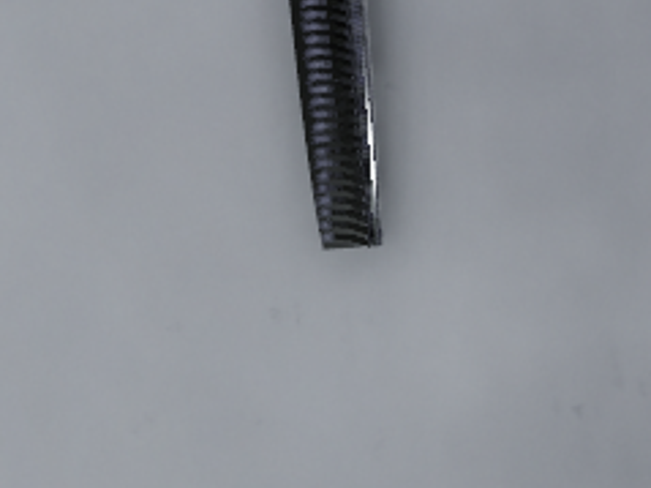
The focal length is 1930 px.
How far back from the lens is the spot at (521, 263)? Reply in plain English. The depth is 315 mm.
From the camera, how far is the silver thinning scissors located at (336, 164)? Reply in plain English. Depth: 317 mm.
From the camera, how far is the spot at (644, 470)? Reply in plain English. 313 mm or so.
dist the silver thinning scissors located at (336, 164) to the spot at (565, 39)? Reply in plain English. My estimate is 42 mm.
